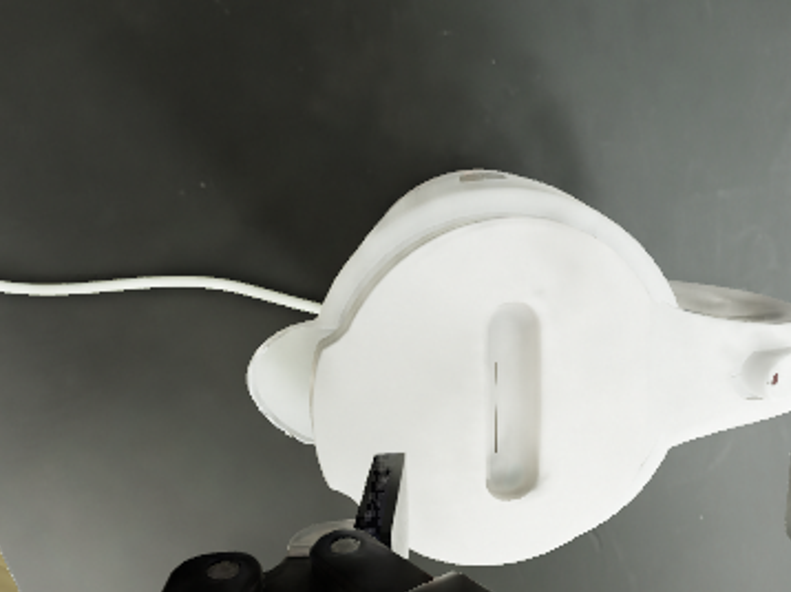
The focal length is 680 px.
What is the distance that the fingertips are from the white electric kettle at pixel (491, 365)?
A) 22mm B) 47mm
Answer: B
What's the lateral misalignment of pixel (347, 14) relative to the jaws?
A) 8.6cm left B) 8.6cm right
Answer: A
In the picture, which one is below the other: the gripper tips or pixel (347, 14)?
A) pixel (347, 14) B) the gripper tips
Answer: B
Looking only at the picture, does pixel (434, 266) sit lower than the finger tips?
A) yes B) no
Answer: B
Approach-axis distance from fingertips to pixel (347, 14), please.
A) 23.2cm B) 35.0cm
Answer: A
